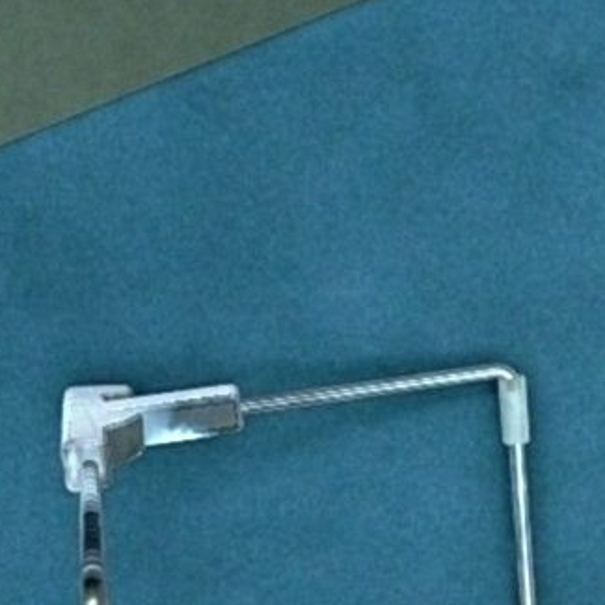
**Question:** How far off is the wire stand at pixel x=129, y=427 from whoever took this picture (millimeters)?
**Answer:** 321 millimeters

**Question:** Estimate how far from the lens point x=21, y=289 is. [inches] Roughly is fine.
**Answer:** 14 inches

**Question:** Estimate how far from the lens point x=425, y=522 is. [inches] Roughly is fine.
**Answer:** 14 inches

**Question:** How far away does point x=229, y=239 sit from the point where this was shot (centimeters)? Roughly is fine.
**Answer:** 35 centimeters

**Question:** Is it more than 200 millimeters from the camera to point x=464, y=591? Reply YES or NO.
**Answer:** YES

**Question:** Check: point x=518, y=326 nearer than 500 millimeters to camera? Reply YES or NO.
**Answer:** YES

